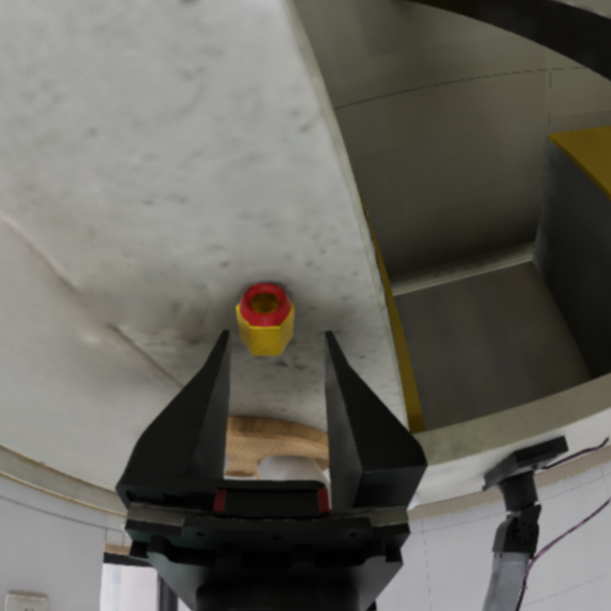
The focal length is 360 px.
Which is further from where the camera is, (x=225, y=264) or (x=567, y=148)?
(x=567, y=148)

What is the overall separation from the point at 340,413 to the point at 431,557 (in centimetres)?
103.5

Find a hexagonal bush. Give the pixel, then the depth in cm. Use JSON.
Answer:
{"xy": [264, 301], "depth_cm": 15.8}

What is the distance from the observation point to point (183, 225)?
0.420 feet

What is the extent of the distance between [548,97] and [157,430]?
119.9 centimetres

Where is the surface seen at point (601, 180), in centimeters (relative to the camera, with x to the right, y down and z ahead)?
(79.2, -32.6, 70.2)

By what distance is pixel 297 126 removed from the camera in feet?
0.335

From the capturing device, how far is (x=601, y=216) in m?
0.743

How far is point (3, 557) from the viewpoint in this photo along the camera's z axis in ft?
1.064

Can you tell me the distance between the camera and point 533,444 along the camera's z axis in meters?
0.482

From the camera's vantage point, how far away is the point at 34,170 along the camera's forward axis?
99 mm

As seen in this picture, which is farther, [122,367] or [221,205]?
[122,367]

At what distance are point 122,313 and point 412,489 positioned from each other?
0.493ft

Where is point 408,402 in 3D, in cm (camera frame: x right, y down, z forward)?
(17.1, 15.9, 56.8)

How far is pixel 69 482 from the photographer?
0.506 m

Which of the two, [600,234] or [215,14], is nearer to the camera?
[215,14]

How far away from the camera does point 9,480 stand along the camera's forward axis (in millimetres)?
400

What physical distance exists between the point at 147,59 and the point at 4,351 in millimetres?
221
